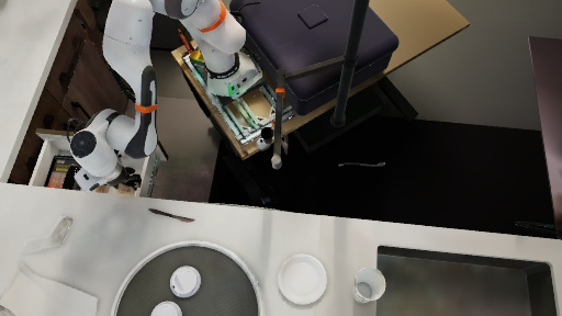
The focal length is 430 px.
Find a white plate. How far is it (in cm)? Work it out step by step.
Position in the image: (299, 274)
Endpoints: (284, 261), (320, 297)
Span in the image = √((320 − 284)² + (297 − 261)²) = 51 px
True span ≈ 15.3 cm
Depth = focal length × true span ÷ span in the image = 430 × 15.3 ÷ 51 = 129.0 cm
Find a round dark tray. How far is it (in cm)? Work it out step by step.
Position in the image: (223, 295)
Endpoints: (125, 278), (255, 278)
Span in the image = 255 − 125 = 130 px
True span ≈ 39.8 cm
Depth = focal length × true span ÷ span in the image = 430 × 39.8 ÷ 130 = 131.6 cm
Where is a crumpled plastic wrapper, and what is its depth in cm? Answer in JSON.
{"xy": [57, 237], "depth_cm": 138.7}
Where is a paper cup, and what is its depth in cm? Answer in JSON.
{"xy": [369, 289], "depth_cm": 132.6}
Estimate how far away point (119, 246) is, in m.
1.39
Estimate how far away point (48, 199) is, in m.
1.45
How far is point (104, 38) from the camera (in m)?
1.06
